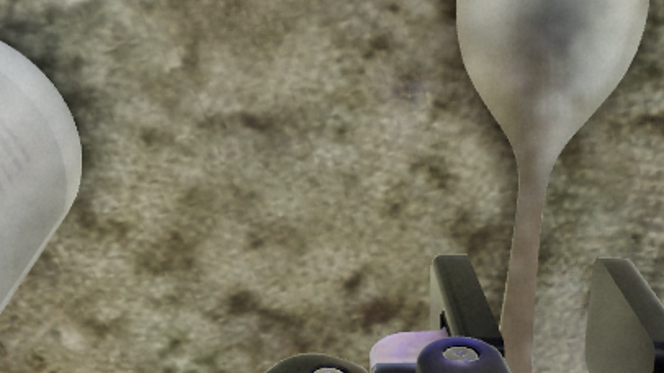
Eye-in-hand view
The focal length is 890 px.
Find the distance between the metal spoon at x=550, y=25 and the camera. Its depth is about 14.9 cm.
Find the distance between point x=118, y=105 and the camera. Its depth is about 17.5 cm.
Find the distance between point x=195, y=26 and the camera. Its depth is about 16.6 cm.
